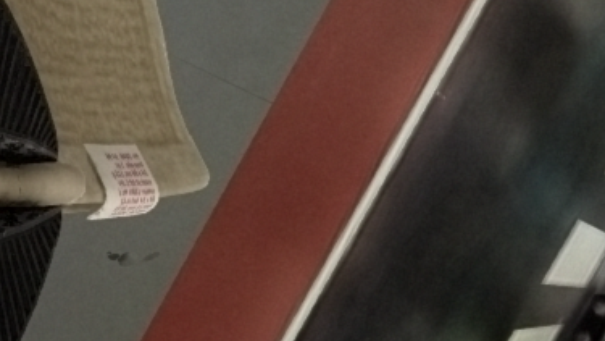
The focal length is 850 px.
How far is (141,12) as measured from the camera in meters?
0.300

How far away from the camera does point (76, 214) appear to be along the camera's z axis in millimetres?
1821

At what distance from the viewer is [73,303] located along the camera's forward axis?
1.971 m

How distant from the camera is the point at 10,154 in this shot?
0.614 feet

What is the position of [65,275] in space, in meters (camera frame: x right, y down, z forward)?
(-0.521, 0.228, 1.897)

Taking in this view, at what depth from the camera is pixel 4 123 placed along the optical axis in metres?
0.164

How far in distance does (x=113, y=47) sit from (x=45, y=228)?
0.360 ft

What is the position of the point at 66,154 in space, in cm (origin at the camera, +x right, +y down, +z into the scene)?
(-6.4, -0.5, 23.2)

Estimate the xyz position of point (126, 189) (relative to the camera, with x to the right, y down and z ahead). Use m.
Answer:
(-0.053, 0.006, 0.258)

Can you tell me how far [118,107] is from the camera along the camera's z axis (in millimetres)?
273

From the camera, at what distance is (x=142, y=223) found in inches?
79.71

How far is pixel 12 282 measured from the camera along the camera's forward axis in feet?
0.555

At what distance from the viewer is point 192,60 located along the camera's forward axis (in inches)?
73.24
